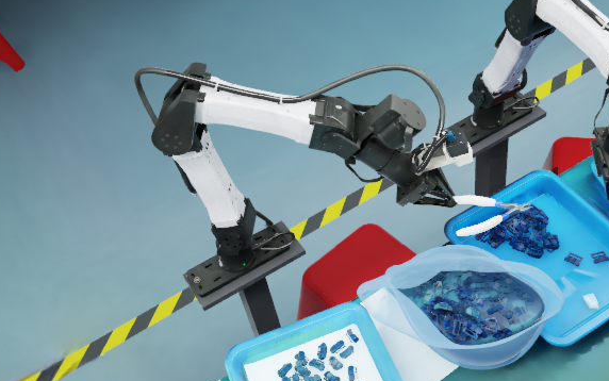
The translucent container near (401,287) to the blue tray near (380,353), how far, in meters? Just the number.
0.12
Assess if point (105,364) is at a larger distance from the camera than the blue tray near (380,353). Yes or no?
Yes.
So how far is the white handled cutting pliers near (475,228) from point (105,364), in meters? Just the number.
1.40
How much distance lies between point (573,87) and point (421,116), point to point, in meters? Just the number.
1.77
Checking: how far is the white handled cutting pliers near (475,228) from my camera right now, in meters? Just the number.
1.23
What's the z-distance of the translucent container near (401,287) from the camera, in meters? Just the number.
1.26
